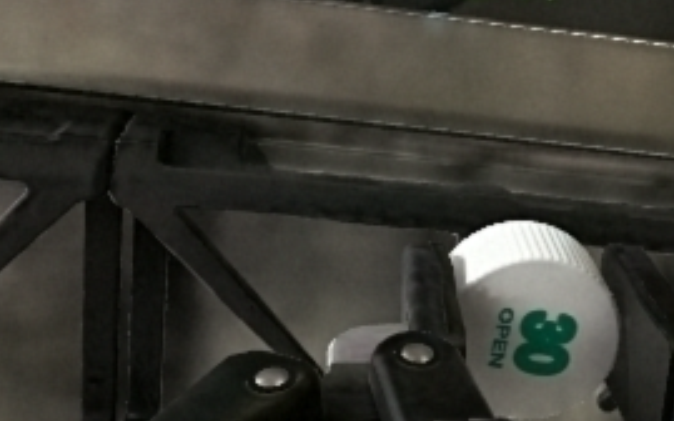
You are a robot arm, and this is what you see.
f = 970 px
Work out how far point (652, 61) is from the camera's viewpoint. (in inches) In this image, the depth of point (652, 61) is roughly 11.0in.
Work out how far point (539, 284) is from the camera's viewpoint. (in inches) In this image, the depth of point (539, 284) is roughly 6.0in.
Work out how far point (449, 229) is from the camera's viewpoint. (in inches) In this image, the depth of point (449, 229) is roughly 10.9in.
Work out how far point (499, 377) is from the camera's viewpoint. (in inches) In this image, the depth of point (499, 377) is roughly 6.2in.
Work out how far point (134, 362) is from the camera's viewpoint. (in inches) In this image, the depth of point (134, 362) is roughly 12.7in.
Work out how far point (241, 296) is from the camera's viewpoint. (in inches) In this image, the depth of point (241, 296) is roughly 11.2in.
